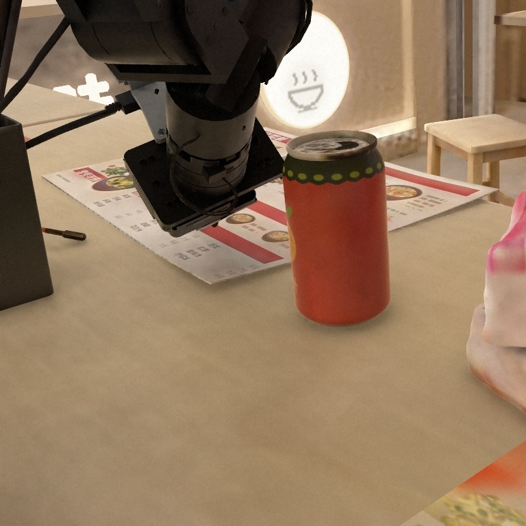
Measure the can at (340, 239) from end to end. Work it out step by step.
Actual size ~ 12.6 cm
Opposite edges: (329, 130), (349, 326)
Size in pixels = sqrt((349 - 329)**2 + (326 - 130)**2) = 197 px
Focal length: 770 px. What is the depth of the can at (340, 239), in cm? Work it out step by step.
Depth = focal length * actual size / size in pixels = 770 * 12.6 / 197 = 49.2 cm
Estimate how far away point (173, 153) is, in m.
0.51
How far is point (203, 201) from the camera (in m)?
0.55
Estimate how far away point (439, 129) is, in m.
2.23
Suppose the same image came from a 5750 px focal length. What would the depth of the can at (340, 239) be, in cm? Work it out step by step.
Depth = focal length * actual size / size in pixels = 5750 * 12.6 / 197 = 367.8 cm
